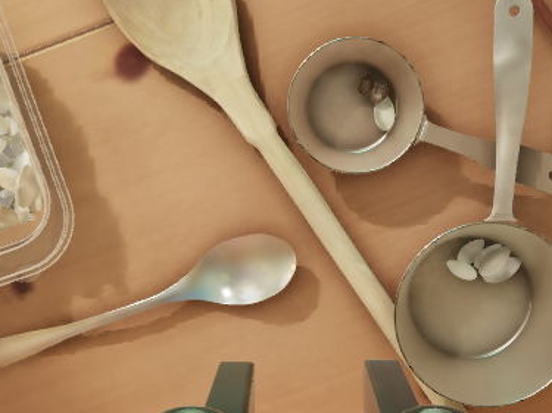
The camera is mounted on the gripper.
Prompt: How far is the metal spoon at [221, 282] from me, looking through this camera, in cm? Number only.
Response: 43.6

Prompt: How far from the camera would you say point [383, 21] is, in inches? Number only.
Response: 16.7

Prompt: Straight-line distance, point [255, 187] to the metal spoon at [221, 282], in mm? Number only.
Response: 49

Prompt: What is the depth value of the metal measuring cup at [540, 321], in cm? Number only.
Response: 42.5

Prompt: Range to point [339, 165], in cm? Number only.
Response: 40.9

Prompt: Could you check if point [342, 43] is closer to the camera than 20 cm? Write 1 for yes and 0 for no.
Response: 0

